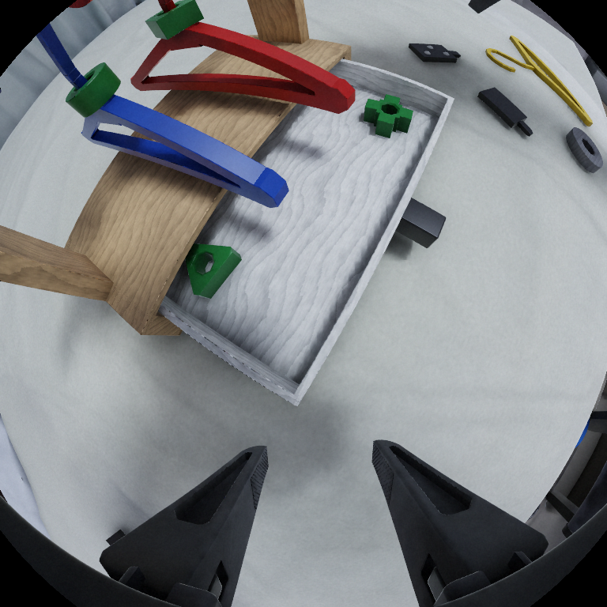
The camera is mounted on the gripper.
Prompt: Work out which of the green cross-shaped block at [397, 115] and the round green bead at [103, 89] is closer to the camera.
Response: Looks like the round green bead.

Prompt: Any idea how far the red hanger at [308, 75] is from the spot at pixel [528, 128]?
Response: Somewhere around 0.20 metres.

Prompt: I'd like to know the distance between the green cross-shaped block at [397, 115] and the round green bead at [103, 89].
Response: Best guess: 0.16 metres.

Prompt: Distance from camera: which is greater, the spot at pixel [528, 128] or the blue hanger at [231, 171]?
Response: The spot at pixel [528, 128] lies farther out.

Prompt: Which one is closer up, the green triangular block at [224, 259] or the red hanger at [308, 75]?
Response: The red hanger is closer to the camera.

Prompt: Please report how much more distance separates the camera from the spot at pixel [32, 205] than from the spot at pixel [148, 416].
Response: Around 0.05 metres, I think.

